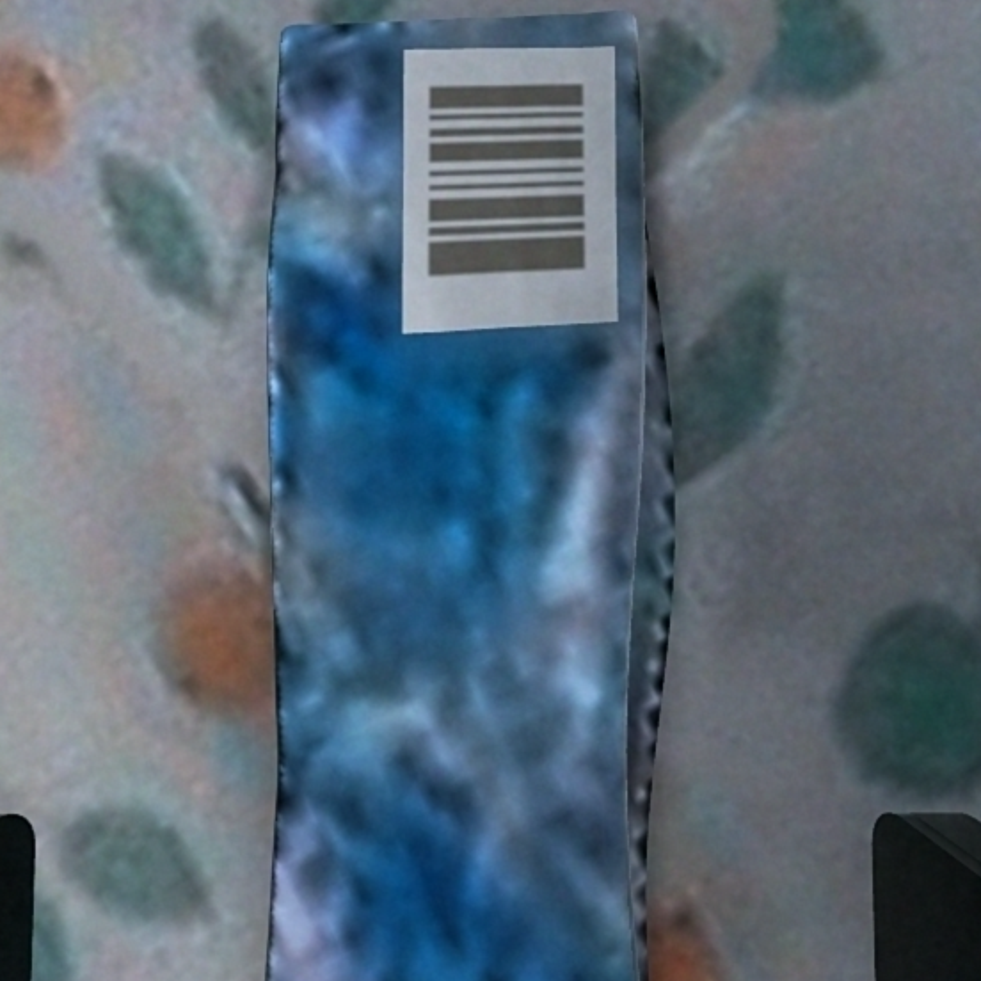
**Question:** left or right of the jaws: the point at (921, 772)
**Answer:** It's right for the point at (921, 772).

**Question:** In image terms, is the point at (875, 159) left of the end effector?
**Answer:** no

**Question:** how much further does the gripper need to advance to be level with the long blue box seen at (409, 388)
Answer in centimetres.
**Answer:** I'd say 1.5 centimetres.

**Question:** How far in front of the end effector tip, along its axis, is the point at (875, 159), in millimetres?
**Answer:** 35 millimetres more.

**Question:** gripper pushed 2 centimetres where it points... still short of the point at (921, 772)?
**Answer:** yes

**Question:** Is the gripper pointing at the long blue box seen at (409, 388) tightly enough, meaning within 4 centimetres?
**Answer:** no

